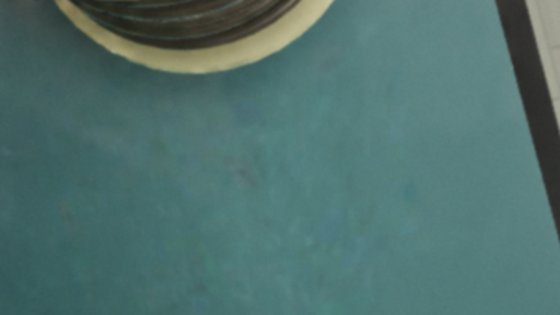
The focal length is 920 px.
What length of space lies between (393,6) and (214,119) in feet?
0.19

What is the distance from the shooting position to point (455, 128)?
249 mm

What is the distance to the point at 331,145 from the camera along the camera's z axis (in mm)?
251

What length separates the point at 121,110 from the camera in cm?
25.7

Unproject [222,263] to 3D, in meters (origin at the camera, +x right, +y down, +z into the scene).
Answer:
(-0.016, 0.029, 0.250)

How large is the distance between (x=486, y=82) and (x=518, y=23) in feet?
0.06

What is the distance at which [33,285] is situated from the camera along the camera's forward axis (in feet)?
0.83

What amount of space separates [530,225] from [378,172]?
0.141ft

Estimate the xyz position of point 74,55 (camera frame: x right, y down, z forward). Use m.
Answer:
(-0.058, -0.029, 0.260)

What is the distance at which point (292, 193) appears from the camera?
251mm

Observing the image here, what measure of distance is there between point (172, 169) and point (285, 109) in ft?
0.12

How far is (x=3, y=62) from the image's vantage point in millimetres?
262

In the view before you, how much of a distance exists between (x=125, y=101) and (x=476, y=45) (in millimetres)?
98

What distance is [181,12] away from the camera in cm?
18.0

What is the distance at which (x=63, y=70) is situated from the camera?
0.26 meters

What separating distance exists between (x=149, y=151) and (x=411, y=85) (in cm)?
7.4

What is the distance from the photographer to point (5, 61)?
262 millimetres

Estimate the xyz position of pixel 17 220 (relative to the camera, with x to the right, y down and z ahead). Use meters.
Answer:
(-0.072, 0.017, 0.256)
